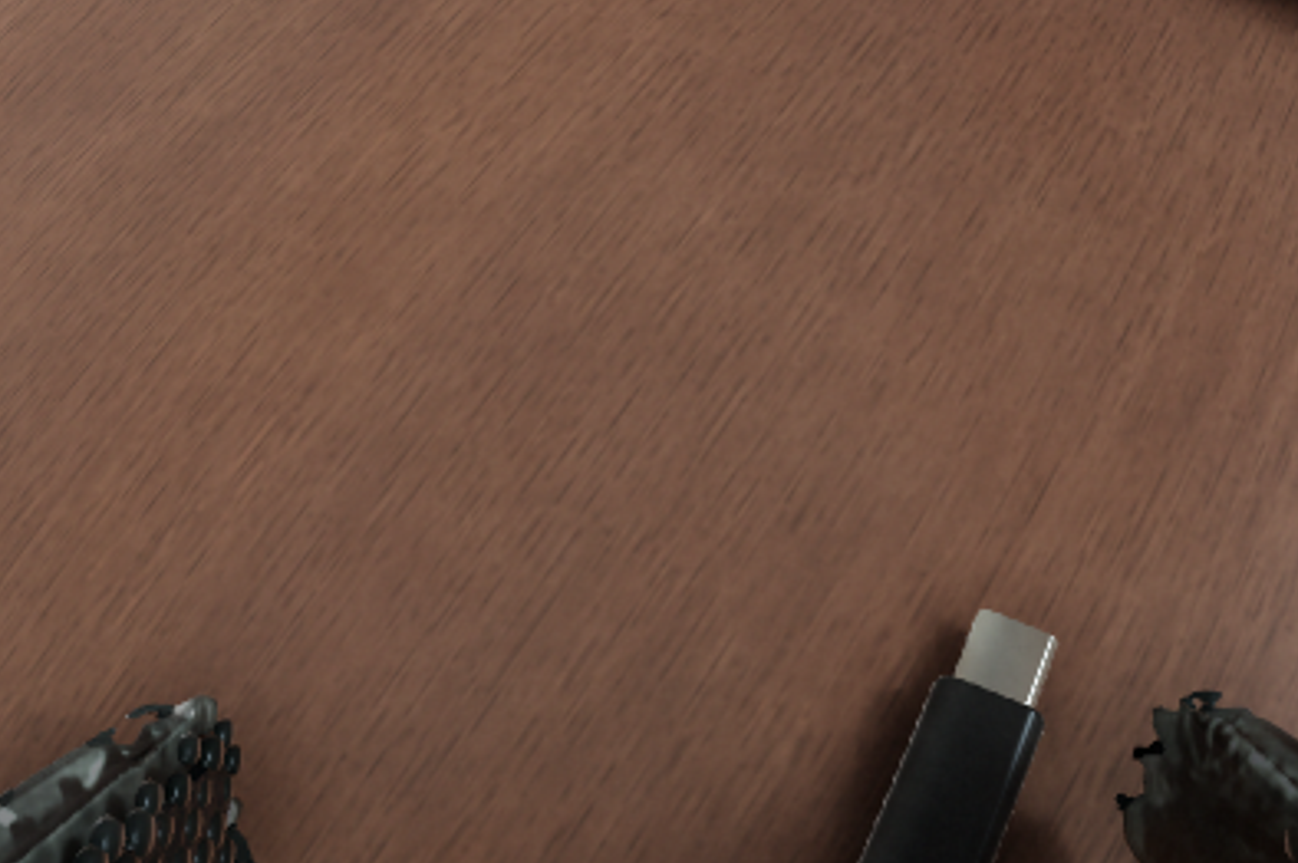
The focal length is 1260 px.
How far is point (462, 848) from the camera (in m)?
0.114
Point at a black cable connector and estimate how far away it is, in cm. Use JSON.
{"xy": [924, 861], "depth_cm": 10.5}
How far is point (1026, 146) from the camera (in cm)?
14.3
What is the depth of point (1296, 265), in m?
0.136
